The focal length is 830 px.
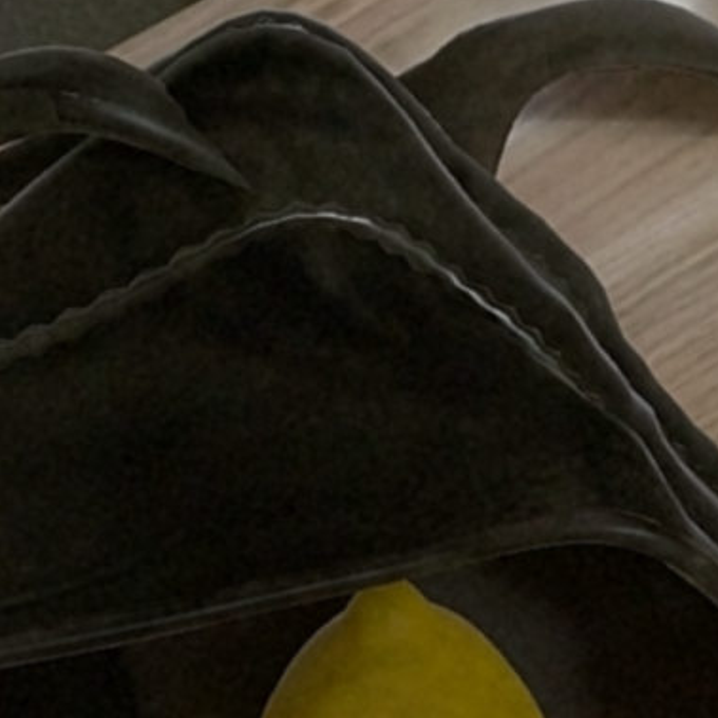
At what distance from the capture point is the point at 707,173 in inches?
8.90

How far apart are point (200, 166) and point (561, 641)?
138 millimetres

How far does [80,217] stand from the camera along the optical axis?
0.422ft

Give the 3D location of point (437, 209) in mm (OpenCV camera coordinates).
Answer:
(13, -23, 128)

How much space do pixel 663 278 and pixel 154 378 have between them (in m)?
0.16

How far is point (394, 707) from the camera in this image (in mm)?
137

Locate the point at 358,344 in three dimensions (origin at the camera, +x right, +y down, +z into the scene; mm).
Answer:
(0, -2, 126)

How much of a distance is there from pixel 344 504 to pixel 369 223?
0.04 m

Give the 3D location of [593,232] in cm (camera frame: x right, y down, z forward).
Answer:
(6.7, -3.6, 22.7)

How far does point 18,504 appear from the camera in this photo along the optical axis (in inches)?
5.05

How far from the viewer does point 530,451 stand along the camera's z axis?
0.12 metres

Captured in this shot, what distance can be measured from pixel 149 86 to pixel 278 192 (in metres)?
0.02

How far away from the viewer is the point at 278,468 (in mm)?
127

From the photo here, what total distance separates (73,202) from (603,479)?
0.294ft

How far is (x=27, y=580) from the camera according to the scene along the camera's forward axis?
0.423 ft

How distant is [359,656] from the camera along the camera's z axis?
0.470 ft

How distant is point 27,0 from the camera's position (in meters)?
1.03
